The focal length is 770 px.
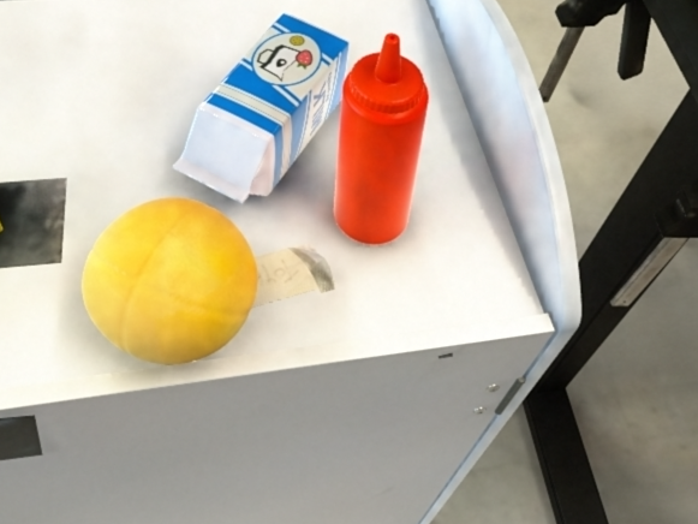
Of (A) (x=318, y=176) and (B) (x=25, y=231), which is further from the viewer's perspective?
(A) (x=318, y=176)

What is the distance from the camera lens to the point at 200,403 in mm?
339

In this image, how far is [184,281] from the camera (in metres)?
0.28

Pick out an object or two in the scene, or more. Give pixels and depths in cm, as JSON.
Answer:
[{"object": "red squeeze bottle", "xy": [374, 119], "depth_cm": 29.5}, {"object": "yellow ball", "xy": [200, 279], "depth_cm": 27.9}]

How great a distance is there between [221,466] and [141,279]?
178mm

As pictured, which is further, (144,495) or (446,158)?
(144,495)

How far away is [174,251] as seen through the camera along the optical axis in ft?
0.91

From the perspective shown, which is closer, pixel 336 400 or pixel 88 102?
pixel 336 400

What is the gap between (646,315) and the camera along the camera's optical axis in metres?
1.34

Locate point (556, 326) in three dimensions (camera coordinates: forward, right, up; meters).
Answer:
(0.351, 0.093, -0.029)

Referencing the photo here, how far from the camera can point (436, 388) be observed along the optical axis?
0.38 metres

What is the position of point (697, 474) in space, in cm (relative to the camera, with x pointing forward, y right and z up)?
(120.0, 53.0, -32.2)

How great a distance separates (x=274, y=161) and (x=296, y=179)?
0.03m

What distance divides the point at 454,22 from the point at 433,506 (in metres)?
0.36

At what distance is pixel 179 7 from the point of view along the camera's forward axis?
1.436 feet

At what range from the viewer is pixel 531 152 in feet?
1.16

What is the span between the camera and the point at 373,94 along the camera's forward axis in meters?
0.29

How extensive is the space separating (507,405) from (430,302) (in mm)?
100
